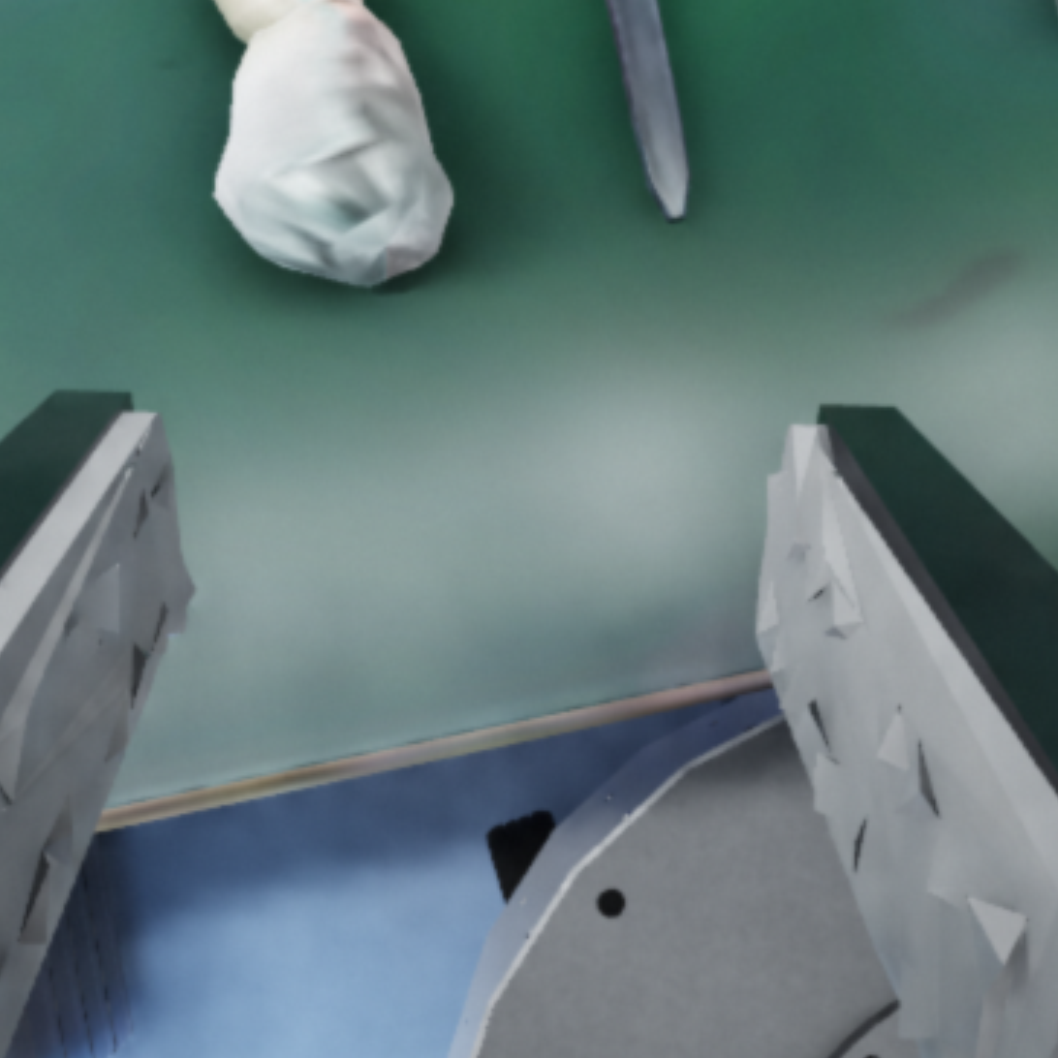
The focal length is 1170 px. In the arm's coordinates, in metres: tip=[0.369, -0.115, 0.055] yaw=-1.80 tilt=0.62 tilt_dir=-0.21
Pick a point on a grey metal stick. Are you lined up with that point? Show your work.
Grey metal stick: pixel (629, 13)
Spot straight below the gripper: (480, 587)
Gap right in the image ~ 0.013 m
Gap up in the image ~ 0.058 m
Image right, in the arm's axes = (cos(yaw), sin(yaw)) = (cos(-1.80), sin(-1.80)) = (-0.227, -0.974)
Image up, in the arm's axes = (-sin(yaw), cos(yaw)) = (0.974, -0.227)
Move = gap right * image right + gap up * image up = 0.013 * (-0.227, -0.974) + 0.058 * (0.974, -0.227) = (0.054, -0.026) m
New position = tip + move = (0.369, -0.115) + (0.054, -0.026) = (0.423, -0.141) m
Distance to move = sqrt(0.054**2 + (-0.026)**2) = 0.060 m
Lined up (within 0.02 m)? 0.060 >= 0.02, so no
